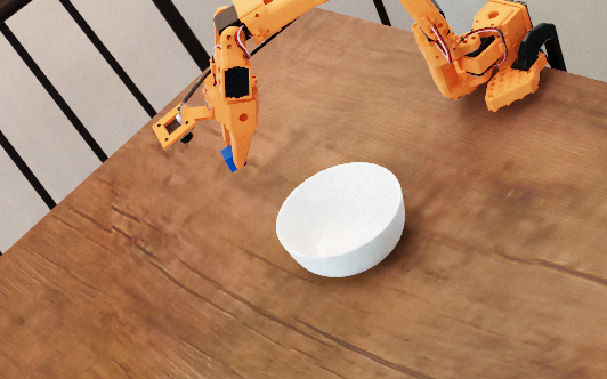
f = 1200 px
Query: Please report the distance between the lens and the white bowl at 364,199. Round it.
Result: Approx. 1.3 meters.
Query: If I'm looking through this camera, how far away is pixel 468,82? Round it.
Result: Approx. 1.3 meters.
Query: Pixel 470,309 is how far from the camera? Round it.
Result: Approx. 1.1 meters.
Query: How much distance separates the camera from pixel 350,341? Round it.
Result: Approx. 1.2 meters.
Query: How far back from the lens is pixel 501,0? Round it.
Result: Approx. 1.3 meters.
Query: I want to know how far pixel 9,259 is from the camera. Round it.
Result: Approx. 1.5 meters.
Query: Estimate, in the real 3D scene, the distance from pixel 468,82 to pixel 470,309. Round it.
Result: Approx. 0.3 meters.
